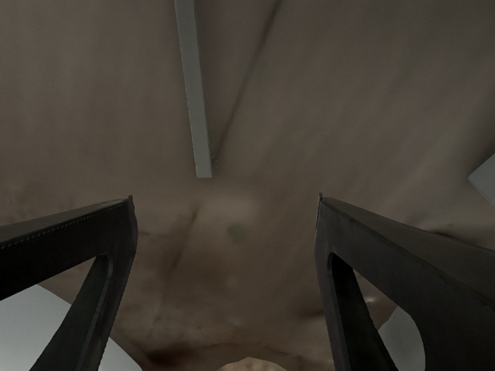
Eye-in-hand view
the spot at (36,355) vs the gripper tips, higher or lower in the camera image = lower
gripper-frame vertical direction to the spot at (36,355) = down
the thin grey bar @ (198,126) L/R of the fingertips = left
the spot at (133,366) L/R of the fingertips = left
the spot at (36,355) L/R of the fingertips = left
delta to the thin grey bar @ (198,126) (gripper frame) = left by 0.026 m, down by 0.011 m, forward by 0.134 m
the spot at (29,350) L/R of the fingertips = left
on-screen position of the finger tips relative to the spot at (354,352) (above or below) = above
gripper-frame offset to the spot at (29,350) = left by 0.153 m, down by 0.165 m, forward by 0.084 m
